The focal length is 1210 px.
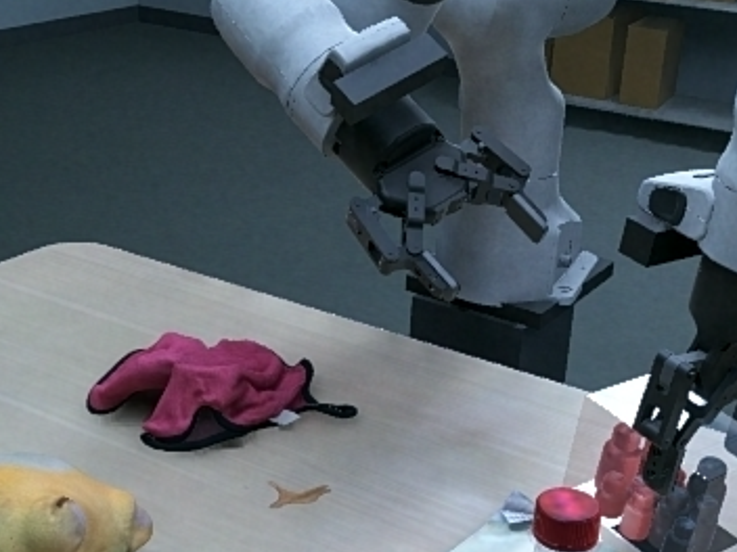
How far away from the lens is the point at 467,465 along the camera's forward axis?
1019 millimetres

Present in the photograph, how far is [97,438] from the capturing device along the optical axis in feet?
3.390

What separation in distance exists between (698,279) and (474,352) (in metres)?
0.596

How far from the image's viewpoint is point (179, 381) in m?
1.017

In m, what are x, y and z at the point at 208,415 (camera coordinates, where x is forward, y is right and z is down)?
(1.026, -0.135, 0.118)

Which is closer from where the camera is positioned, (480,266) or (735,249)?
(735,249)

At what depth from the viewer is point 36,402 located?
3.563 ft

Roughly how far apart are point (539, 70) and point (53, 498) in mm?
683

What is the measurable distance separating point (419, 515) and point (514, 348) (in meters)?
0.392

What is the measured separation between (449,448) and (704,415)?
0.332 metres

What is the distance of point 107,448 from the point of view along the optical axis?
1018mm

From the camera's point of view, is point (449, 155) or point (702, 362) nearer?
point (702, 362)

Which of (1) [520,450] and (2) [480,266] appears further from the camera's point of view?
(2) [480,266]

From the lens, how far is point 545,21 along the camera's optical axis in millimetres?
1201

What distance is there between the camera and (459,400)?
1127 millimetres

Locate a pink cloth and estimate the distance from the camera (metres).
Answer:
(208, 406), 1.019 metres

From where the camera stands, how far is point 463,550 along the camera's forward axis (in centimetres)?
89.0

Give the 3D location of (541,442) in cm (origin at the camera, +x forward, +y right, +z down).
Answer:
(106.1, 15.3, 14.7)
